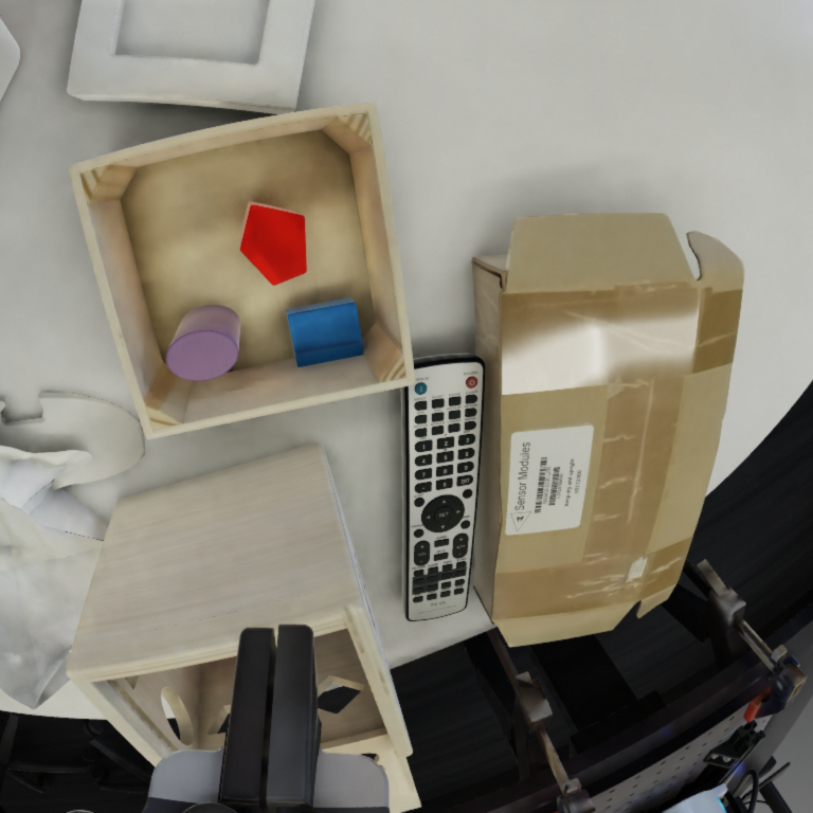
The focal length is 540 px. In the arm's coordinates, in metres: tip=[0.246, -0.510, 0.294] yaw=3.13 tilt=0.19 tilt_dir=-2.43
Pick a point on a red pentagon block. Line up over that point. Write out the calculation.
Red pentagon block: pixel (277, 251)
Spot straight below the gripper: (258, 341)
Offset right in the picture ~ 0.010 m
Offset up in the picture ~ 0.057 m
Picture right, in the arm's axes = (cos(yaw), sin(yaw)) = (cos(3.13), sin(3.13)) = (-1.000, 0.012)
Picture up, in the arm's axes = (-sin(yaw), cos(yaw)) = (-0.012, -1.000)
Move = offset right * picture right + offset up * picture up = 0.010 * (-1.000, 0.012) + 0.057 * (-0.012, -1.000) = (-0.011, -0.057) m
Goal = tip + move = (0.246, -0.510) + (-0.011, -0.057) = (0.235, -0.567) m
Distance to move = sqrt((-0.011)**2 + (-0.057)**2) = 0.058 m
Lined up already (within 0.02 m)? 0.058 >= 0.02, so no
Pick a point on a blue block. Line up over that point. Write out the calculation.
Blue block: pixel (342, 337)
Spot straight below the gripper: (258, 341)
Offset right in the picture ~ 0.044 m
Offset up in the picture ~ 0.006 m
Picture right, in the arm's axes = (cos(yaw), sin(yaw)) = (cos(3.13), sin(3.13)) = (-1.000, 0.012)
Picture up, in the arm's axes = (-sin(yaw), cos(yaw)) = (-0.012, -1.000)
Move = offset right * picture right + offset up * picture up = 0.044 * (-1.000, 0.012) + 0.006 * (-0.012, -1.000) = (-0.044, -0.005) m
Goal = tip + move = (0.246, -0.510) + (-0.044, -0.005) = (0.202, -0.515) m
Distance to move = sqrt((-0.044)**2 + (-0.005)**2) = 0.044 m
Lined up already (within 0.02 m)? 0.044 >= 0.02, so no
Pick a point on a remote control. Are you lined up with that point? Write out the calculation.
Remote control: pixel (444, 459)
Spot straight below the gripper: (258, 341)
Offset right in the picture ~ 0.107 m
Offset up in the picture ~ -0.074 m
Picture right, in the arm's axes = (cos(yaw), sin(yaw)) = (cos(3.13), sin(3.13)) = (-1.000, 0.012)
Picture up, in the arm's axes = (-sin(yaw), cos(yaw)) = (-0.012, -1.000)
Move = offset right * picture right + offset up * picture up = 0.107 * (-1.000, 0.012) + (-0.074) * (-0.012, -1.000) = (-0.106, 0.075) m
Goal = tip + move = (0.246, -0.510) + (-0.106, 0.075) = (0.140, -0.435) m
Distance to move = sqrt((-0.106)**2 + 0.075**2) = 0.130 m
Lined up (within 0.02 m)? 0.130 >= 0.02, so no
